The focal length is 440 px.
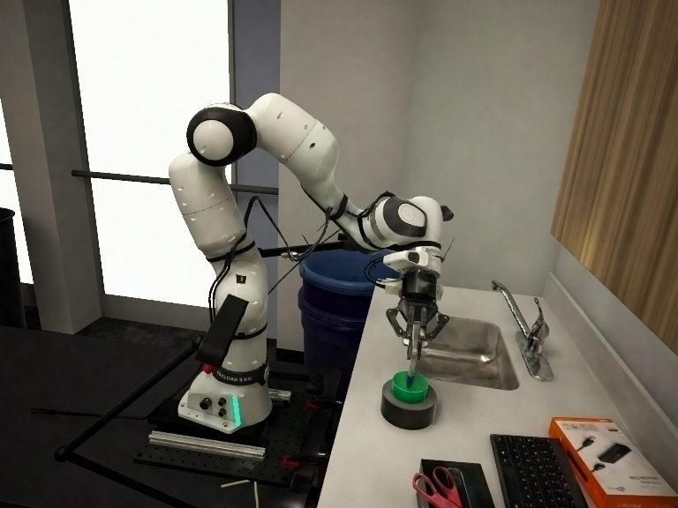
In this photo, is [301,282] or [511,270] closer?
[511,270]

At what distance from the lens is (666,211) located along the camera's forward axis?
1.047ft

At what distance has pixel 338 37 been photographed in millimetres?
2044

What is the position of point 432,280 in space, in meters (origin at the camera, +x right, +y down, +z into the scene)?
(0.195, 0.055, 0.928)

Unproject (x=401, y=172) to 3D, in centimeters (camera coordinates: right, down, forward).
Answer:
(30.7, -40.3, 218.2)

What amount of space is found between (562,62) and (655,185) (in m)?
1.379

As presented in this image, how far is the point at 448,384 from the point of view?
1.088 m

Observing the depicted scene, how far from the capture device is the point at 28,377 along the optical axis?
124.5cm

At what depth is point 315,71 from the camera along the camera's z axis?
6.917 feet

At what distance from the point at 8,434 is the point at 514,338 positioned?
134.8 centimetres

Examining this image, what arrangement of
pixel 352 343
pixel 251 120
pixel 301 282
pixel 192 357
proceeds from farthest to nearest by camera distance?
pixel 301 282
pixel 352 343
pixel 192 357
pixel 251 120

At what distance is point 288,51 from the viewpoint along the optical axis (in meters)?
2.102

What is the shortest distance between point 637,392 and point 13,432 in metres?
1.414

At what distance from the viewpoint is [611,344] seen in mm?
1114

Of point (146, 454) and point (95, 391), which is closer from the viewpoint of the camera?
point (146, 454)

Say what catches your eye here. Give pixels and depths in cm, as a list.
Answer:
- faucet (521, 322): 126.3 cm
- red scissors (451, 495): 67.2 cm
- tape roll (418, 414): 91.4 cm

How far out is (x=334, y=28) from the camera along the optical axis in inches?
80.17

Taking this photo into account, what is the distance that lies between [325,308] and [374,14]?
1.334 metres
